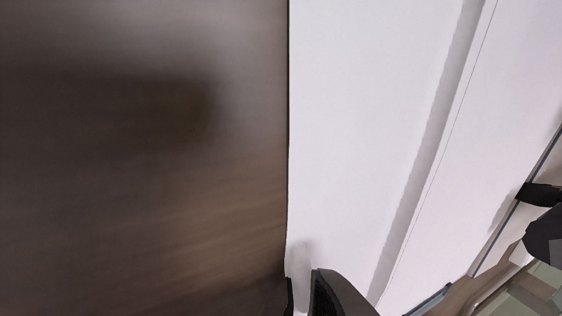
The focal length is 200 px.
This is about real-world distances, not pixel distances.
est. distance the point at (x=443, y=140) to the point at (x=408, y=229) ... 5 cm.
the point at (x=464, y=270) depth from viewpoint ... 25 cm.
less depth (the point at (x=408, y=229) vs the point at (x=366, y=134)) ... The point at (x=366, y=134).
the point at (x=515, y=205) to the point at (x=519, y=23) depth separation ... 14 cm.
